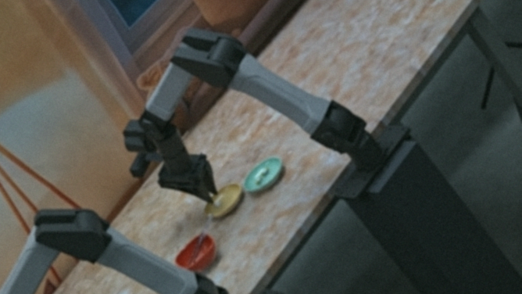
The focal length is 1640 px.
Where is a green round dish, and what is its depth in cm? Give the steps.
Pixel: (270, 177)
Opposite edges: (248, 190), (279, 159)
Size in the image = √((279 - 248)² + (190 - 159)²) = 44 px
Actual size ≈ 9.7 cm
Depth = focal length · actual size / size in the image = 1640 · 9.7 / 44 = 361.5 cm
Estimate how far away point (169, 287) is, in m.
3.056
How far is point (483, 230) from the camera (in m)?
3.392
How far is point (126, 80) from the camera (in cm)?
387.1
